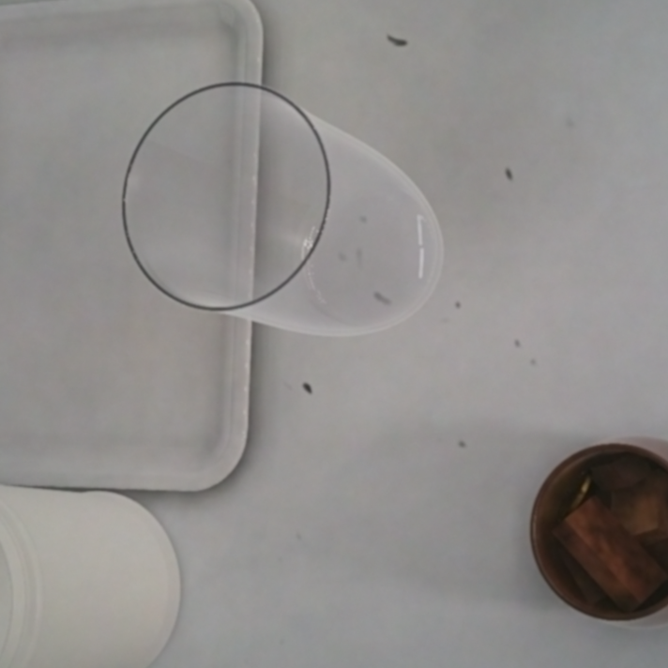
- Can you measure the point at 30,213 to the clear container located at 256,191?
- 16 centimetres
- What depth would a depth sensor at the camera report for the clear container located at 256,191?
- 72 centimetres
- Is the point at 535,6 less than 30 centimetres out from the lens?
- No
